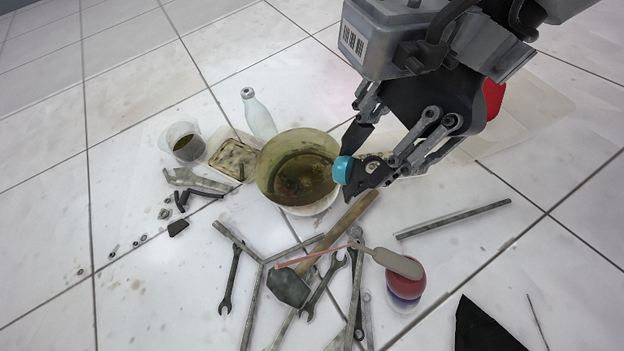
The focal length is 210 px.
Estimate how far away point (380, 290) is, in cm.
33.8
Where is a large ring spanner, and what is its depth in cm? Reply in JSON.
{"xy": [357, 274], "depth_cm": 33.8}
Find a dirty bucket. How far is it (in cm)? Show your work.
Location: (283, 180)
Endpoints: (296, 215), (298, 127)
Size in the image = sqrt((298 - 296)^2 + (215 - 127)^2) = 88 px
Real size ≈ 17.1 cm
Depth = focal length * real size / size in the image = 210 * 17.1 / 88 = 40.8 cm
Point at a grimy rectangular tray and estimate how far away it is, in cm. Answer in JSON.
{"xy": [230, 156], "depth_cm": 50.9}
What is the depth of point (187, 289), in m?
0.379
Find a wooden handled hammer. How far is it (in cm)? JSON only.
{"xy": [284, 278], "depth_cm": 33.8}
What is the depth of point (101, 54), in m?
0.857
